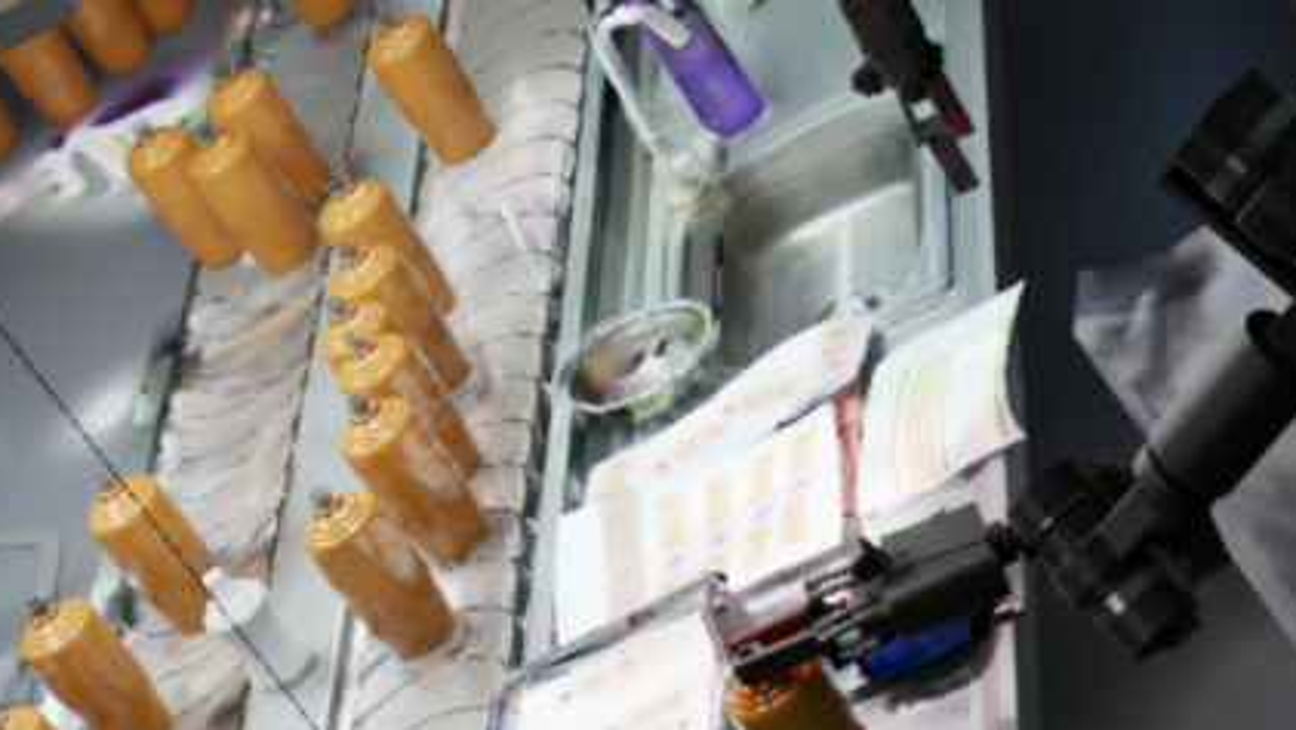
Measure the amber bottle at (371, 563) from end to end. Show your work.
Physical span ≈ 19.5 cm
Edges: (313, 490), (438, 646)
Span in pixels = sqrt((438 - 313)^2 + (646 - 490)^2) = 200 px
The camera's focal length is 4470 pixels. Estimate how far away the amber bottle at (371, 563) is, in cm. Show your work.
Distance = focal length * physical span / span in pixels = 4470 * 19.5 / 200 = 435.8 cm
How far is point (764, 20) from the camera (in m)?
4.930
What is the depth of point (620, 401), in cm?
446.5
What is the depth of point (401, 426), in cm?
428.7
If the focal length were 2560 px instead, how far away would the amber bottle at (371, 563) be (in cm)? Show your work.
Distance = focal length * physical span / span in pixels = 2560 * 19.5 / 200 = 249.6 cm
